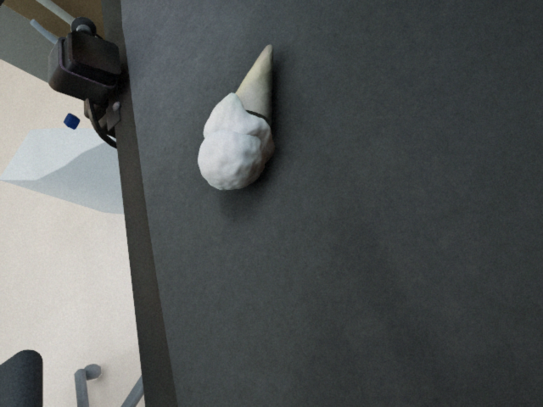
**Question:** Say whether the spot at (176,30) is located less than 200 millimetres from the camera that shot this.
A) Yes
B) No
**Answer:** B

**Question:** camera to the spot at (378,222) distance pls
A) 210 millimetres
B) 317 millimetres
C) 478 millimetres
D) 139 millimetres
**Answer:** A

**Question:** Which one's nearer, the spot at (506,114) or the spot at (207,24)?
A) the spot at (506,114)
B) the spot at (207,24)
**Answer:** A

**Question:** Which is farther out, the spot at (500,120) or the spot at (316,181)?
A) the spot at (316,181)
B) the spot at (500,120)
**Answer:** A

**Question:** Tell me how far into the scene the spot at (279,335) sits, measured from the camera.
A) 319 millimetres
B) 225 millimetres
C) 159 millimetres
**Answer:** B

